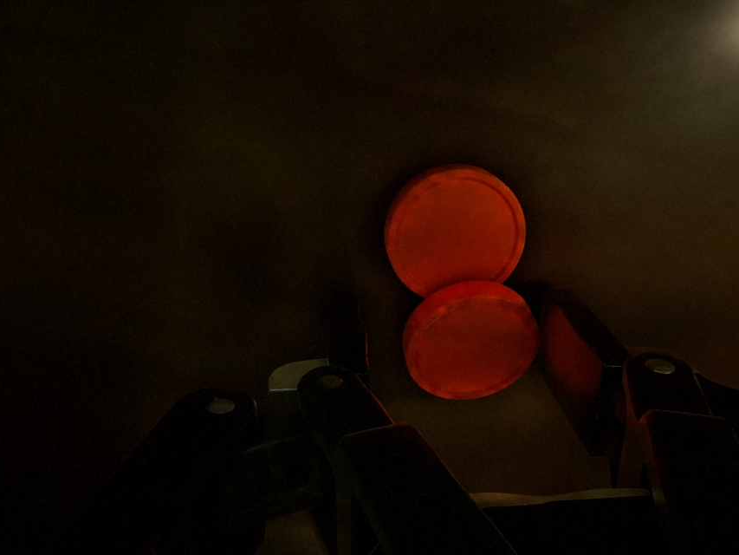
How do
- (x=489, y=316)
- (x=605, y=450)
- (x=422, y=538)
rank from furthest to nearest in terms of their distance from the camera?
(x=489, y=316) > (x=605, y=450) > (x=422, y=538)

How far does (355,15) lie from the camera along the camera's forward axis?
5.83 inches

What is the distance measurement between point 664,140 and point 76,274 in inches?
5.42

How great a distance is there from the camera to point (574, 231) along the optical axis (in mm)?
169

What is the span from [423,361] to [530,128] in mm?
58

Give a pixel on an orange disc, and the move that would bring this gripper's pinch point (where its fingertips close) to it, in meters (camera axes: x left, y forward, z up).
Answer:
[471, 363], offset (-0.006, -0.003, -0.008)

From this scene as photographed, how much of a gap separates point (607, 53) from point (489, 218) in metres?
0.044

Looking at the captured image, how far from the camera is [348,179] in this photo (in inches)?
6.29

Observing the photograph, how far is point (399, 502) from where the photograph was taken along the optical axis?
0.284 ft

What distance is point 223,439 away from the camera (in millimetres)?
108

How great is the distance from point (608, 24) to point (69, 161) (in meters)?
0.120

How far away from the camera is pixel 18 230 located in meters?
0.157

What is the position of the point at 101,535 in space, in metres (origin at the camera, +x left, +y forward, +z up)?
(0.034, 0.088, -0.032)

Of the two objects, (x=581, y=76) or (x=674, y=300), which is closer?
(x=581, y=76)

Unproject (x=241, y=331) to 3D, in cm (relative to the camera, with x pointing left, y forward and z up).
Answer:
(3.1, 17.0, -1.3)

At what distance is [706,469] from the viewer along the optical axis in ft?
0.304

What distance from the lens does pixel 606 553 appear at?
0.290ft

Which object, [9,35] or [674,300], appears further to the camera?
[674,300]
